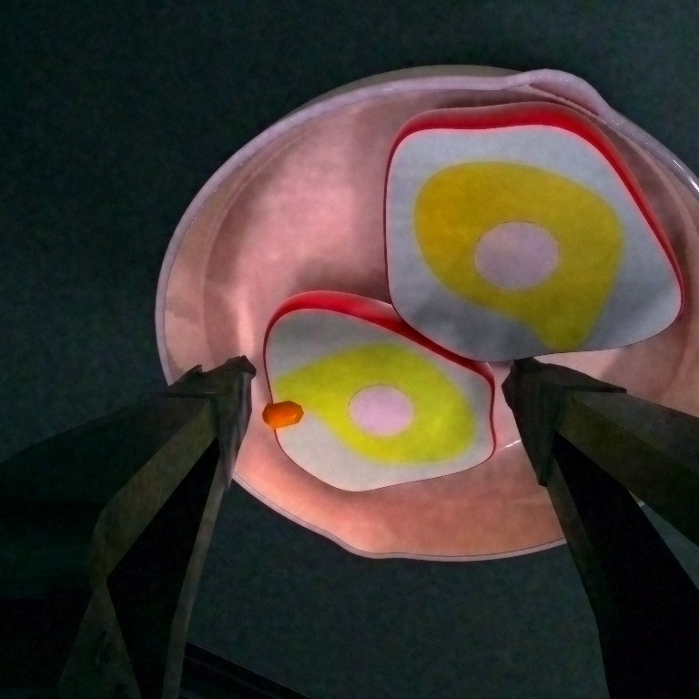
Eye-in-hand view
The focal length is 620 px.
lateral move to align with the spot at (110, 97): 64 millimeters left.
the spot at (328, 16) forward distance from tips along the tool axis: 20 millimeters.
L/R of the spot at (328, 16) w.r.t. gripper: Left.
